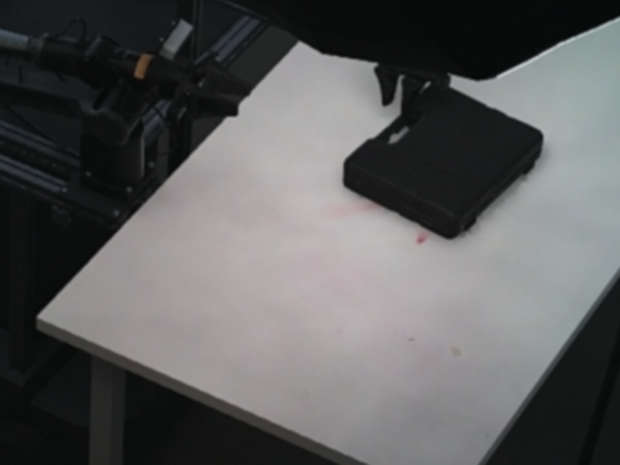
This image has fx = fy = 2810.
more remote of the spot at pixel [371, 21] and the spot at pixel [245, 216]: spot at pixel [245, 216]
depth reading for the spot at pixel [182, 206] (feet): 14
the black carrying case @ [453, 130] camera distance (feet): 15
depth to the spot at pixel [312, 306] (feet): 14
